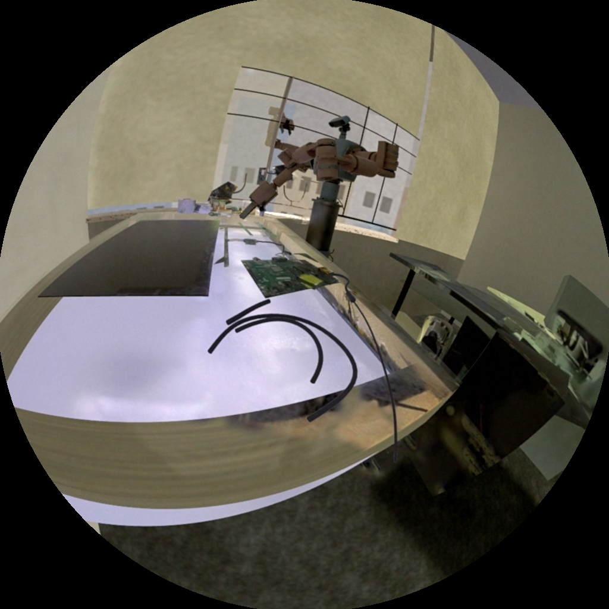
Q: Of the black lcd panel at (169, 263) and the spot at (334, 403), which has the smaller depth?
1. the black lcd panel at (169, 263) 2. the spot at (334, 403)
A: 2
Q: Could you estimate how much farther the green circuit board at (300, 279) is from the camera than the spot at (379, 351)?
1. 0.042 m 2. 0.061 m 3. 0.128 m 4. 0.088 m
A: 3
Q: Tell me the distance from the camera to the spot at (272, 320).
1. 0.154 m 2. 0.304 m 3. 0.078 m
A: 2
